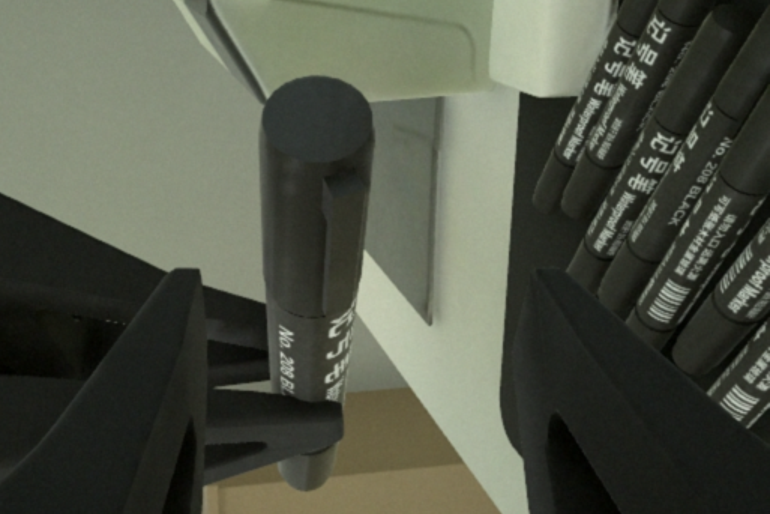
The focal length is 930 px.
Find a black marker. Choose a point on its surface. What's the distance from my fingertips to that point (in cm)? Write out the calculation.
Where the fingertips would meet: pixel (362, 307), depth ≈ 10.0 cm
Black marker: pixel (306, 142), depth ≈ 11.0 cm
Forward = object depth - fingertip depth = 11.0 - 10.0 = 1.0 cm
Right of the fingertips ≈ -0.6 cm
Down from the fingertips ≈ -1.9 cm
Straight-line distance = sqrt(forward^2 + right^2 + down^2) = sqrt(1.0^2 + (-0.6)^2 + (-1.9)^2) = 2.2 cm
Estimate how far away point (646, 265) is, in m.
0.313
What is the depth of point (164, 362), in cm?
7.5
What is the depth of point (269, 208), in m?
0.123
